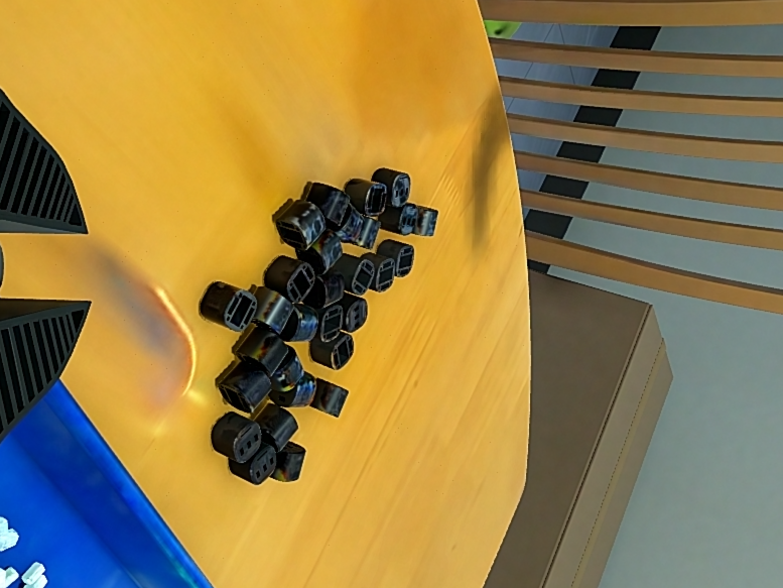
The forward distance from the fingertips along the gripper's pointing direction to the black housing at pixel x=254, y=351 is 147 mm.
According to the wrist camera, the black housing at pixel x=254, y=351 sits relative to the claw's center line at 34 mm down.
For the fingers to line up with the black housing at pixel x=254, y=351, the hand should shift 7 mm right.
